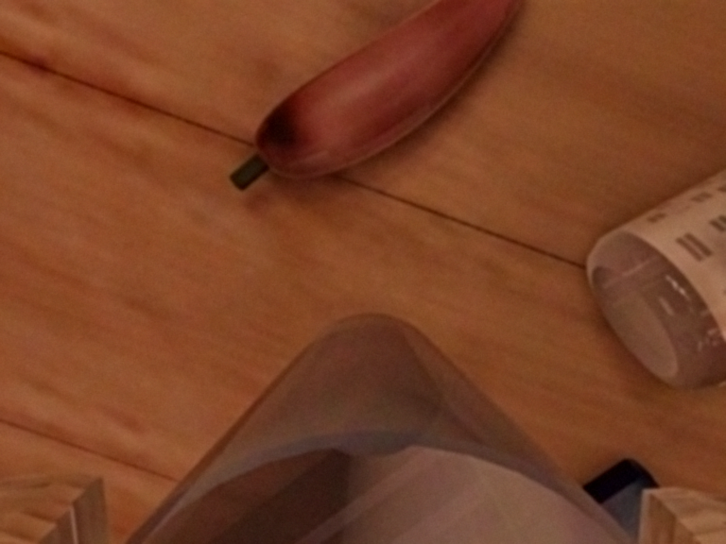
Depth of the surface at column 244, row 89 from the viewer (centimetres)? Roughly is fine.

21

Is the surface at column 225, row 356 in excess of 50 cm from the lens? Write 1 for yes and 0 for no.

0

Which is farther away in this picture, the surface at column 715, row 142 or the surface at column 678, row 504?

surface at column 715, row 142

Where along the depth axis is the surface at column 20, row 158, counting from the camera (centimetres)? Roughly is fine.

21

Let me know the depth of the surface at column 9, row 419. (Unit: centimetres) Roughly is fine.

23

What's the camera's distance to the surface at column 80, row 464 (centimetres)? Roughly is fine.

23

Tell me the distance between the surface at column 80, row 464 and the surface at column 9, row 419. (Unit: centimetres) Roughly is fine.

4

